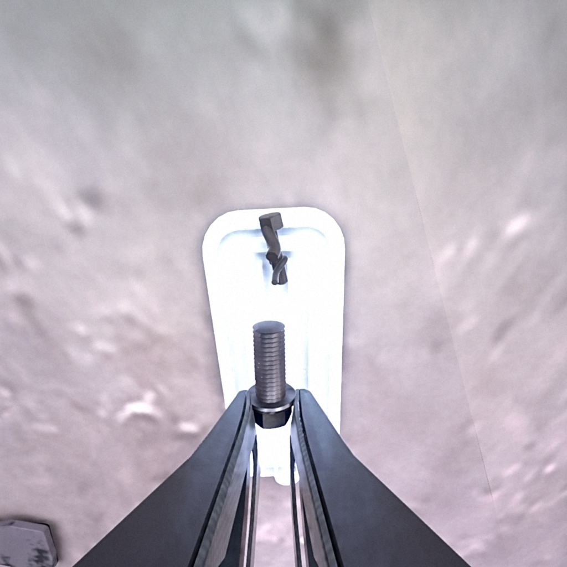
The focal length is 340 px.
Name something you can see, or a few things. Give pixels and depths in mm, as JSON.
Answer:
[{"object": "dark metal scrap", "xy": [273, 256], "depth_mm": 85}, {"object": "bolt", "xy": [272, 393], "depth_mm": 88}]

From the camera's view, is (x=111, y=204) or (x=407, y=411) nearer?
(x=111, y=204)

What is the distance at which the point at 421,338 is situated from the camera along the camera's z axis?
12.0 cm

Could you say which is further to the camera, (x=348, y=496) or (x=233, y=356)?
(x=233, y=356)

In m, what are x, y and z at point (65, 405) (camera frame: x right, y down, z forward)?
(-0.084, 0.047, 0.129)

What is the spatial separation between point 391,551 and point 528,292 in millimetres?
109

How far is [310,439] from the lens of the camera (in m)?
0.07

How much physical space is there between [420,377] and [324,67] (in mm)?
108

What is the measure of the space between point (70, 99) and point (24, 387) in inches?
4.05

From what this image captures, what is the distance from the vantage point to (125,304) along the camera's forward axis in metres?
0.11

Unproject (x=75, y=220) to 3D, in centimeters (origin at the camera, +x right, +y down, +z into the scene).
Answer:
(-6.2, -1.9, 10.0)

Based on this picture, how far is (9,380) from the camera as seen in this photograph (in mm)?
123

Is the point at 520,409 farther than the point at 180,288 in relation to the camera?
Yes

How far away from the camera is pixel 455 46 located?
0.09m

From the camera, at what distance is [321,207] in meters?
0.10

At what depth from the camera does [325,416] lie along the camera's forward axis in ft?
0.26

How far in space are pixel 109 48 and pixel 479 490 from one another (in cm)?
21.5

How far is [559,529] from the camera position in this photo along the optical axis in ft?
0.56
